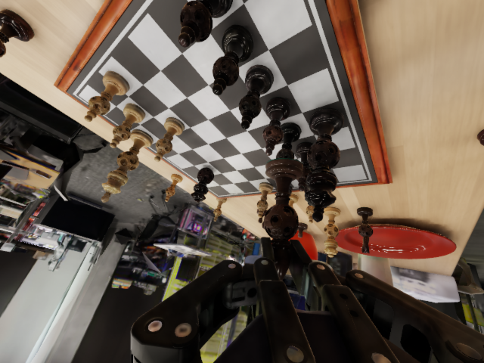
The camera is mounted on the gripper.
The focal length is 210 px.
What's the fingertip-to-target distance if the target is the dark pawn seen at <234, 51> in cm? Just the number.
Answer:
16.5
